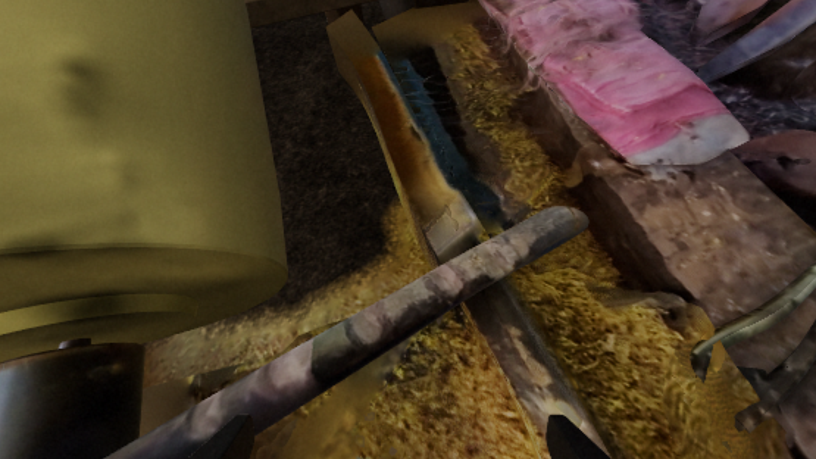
In the wrist camera view, aligning the jaws with the point at [190, 78] takes a move of 17.9 cm to the left and 12.1 cm up.
In this image, the point at [158, 300] sits on the gripper's left.
Viewed through the wrist-mounted camera, the point at [430, 121] is displaced vertically from the gripper's boresight by 8.5 cm up.
Counting only the direction the gripper points, the point at [190, 78] is ahead of the jaw tips by 21.1 cm.
